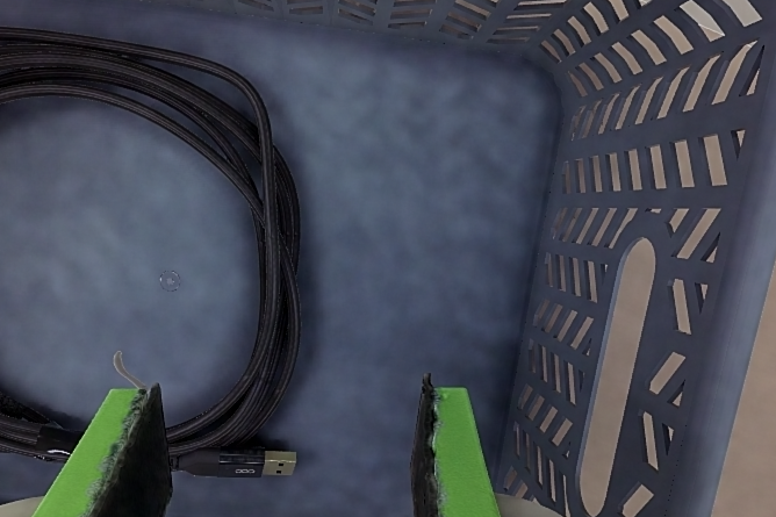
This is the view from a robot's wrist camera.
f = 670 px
Input: What's the approach distance from the fingertips to the point at column 307, row 278 (mm)? Just the number.
Output: 146
Input: Before grasping the blue-grey plastic basket @ column 478, row 142, should you move the gripper right? (Y/N)
Output: Y
Input: What left-right and up-down translation of the end effector aligns it with the point at column 514, row 158, leaving depth alone (mm)?
Output: right by 74 and up by 17
Input: The point at column 756, row 123 - right of the hand or not? (Y/N)
Output: Y
Input: Tell me how much farther the gripper must advance to line up with the blue-grey plastic basket @ column 478, row 142. Answer in mm. Just the number.
Output: 159
Input: How much approach distance remains between the fingertips and the point at column 756, row 123 (mm)? Just the number.
Output: 42
